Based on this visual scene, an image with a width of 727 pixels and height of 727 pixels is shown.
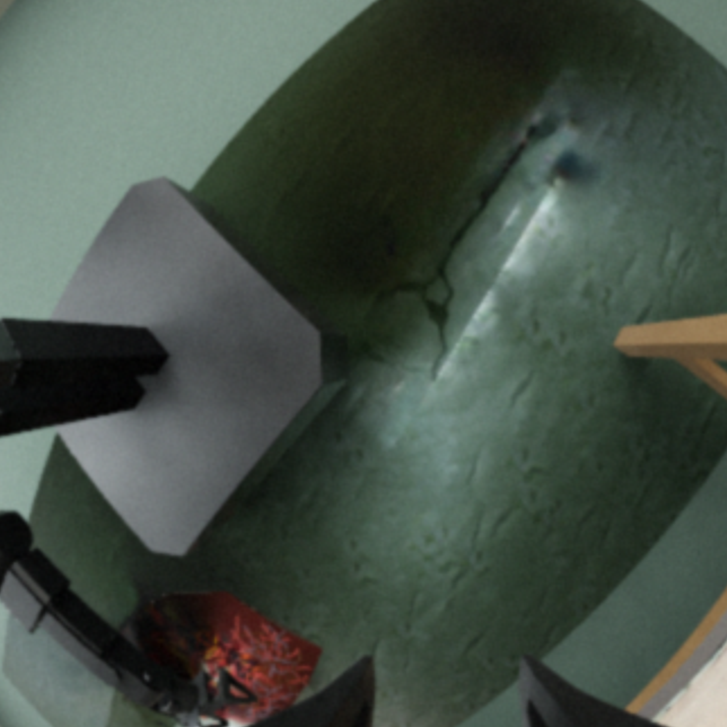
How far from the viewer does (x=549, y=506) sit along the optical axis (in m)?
0.894

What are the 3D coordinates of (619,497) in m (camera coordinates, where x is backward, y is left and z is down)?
(-0.861, -0.591, 0.321)

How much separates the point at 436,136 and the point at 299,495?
35.60 inches

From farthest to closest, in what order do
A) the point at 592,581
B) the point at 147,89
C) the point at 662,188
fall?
the point at 147,89, the point at 592,581, the point at 662,188

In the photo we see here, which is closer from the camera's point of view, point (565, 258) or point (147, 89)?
point (565, 258)

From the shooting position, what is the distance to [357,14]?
94.7 cm

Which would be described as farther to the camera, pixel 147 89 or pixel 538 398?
pixel 147 89

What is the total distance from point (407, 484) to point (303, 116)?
0.928 metres

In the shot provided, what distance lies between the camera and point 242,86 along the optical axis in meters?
1.010

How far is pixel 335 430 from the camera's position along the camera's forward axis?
979 mm

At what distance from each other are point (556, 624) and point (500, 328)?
771 mm

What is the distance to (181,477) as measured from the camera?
2.581 feet

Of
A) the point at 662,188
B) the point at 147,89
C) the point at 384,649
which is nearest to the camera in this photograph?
the point at 662,188

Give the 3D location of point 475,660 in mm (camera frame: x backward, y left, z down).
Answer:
(-937, -262, 786)

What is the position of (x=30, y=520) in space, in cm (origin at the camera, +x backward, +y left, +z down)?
(-121.2, 124.6, 54.7)

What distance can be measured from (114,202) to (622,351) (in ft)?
4.638

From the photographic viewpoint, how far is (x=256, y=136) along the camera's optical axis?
39.38 inches

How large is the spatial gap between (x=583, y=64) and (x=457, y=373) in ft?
2.888

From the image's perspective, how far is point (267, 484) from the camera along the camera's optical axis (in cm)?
101.6

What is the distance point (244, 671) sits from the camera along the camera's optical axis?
3.353ft

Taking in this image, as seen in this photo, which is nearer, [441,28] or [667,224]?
[667,224]

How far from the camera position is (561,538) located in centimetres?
89.0

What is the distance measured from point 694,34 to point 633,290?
90.6 cm
